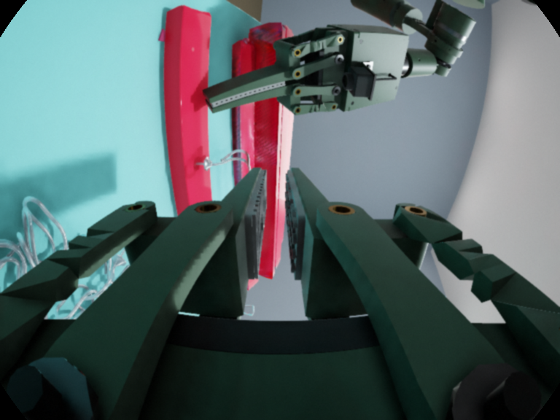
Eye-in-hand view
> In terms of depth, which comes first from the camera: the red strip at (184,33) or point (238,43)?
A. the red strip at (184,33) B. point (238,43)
A
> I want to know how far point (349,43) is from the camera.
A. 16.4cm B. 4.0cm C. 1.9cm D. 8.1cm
A
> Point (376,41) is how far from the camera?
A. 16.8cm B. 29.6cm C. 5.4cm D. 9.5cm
A
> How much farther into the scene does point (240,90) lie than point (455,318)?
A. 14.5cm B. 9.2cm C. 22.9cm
A
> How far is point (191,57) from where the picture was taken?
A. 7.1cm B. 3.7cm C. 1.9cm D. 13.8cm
D
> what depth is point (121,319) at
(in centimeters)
1.8cm
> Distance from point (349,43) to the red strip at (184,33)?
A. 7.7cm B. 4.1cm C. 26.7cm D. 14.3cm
D
